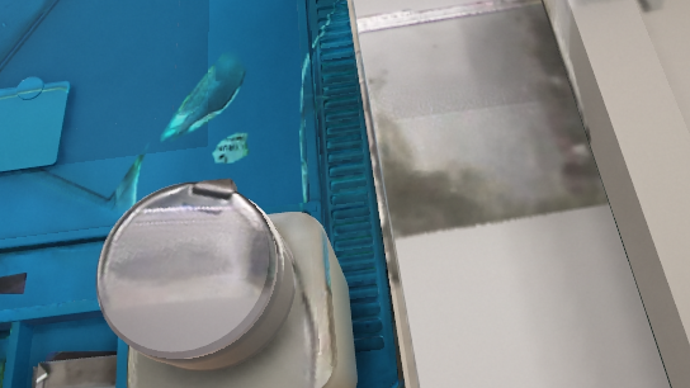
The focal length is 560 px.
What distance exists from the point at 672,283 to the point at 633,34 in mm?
47

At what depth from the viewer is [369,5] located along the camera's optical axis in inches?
5.51

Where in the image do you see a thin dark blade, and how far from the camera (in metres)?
(8, 284), 0.178 metres

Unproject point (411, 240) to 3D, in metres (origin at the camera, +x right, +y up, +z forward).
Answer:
(0.014, -0.010, 0.114)

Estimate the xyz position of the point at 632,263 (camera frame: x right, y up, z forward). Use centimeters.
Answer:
(5.0, -1.2, 9.4)

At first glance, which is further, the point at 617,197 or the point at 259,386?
the point at 259,386

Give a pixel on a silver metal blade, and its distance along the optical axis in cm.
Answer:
[53, 381], 22.6 cm

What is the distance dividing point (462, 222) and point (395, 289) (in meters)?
0.02

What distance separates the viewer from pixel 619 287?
0.11 metres

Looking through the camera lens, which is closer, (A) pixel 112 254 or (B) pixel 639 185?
(B) pixel 639 185

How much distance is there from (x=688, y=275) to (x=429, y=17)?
0.274ft

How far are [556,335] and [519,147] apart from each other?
0.132 ft

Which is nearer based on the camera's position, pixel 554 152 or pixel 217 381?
pixel 554 152

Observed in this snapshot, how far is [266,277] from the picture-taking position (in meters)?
0.12

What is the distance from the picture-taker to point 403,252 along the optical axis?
11.4cm

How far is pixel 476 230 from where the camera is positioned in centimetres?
11.4

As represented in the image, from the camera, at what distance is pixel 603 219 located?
11.1 centimetres

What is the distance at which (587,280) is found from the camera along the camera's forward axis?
107mm

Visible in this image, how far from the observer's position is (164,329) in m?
0.12
